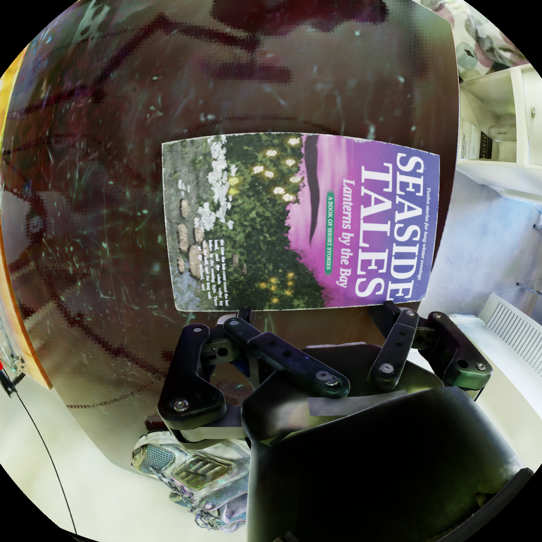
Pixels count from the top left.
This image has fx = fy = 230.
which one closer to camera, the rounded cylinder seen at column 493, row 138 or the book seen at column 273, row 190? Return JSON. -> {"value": "book"}
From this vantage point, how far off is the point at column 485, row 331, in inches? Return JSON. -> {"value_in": 39.5}
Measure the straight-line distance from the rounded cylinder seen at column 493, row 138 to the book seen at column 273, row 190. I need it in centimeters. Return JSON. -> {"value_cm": 140.2}
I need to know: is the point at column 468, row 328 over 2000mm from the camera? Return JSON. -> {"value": false}
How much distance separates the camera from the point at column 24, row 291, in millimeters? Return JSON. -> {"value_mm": 167}
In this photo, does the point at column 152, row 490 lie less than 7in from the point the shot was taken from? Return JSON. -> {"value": false}
